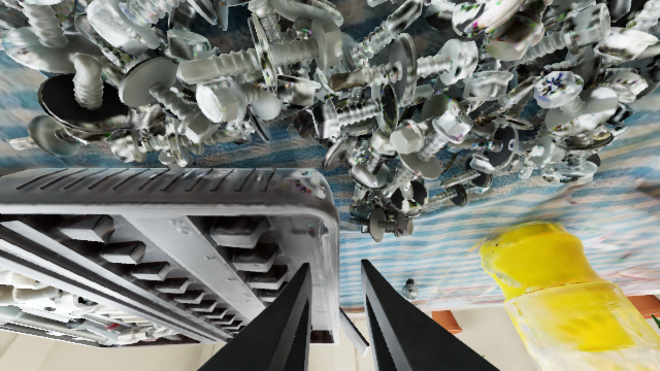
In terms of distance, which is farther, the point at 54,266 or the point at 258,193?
the point at 54,266

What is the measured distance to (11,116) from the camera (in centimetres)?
7.5

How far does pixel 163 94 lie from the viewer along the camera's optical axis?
4.8 centimetres

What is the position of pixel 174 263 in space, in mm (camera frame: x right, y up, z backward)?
(-84, -42, -121)

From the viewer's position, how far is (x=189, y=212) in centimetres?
6.6

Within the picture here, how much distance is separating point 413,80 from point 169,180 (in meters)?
0.08

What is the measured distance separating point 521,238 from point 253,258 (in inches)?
5.82

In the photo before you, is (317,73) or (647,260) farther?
(647,260)

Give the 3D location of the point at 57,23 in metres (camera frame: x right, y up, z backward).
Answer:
(-0.051, 0.030, -0.042)

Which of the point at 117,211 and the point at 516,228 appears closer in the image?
the point at 117,211

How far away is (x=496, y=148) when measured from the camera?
6.8cm

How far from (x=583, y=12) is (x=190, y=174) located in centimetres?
10.9

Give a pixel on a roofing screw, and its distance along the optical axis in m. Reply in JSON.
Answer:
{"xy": [129, 145], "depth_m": 0.053}

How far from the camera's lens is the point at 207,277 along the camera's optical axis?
0.356 ft

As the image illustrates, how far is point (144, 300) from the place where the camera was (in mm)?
137

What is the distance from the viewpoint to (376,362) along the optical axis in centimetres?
8.1

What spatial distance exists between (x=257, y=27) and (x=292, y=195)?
0.136 ft

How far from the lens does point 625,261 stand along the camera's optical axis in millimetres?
182
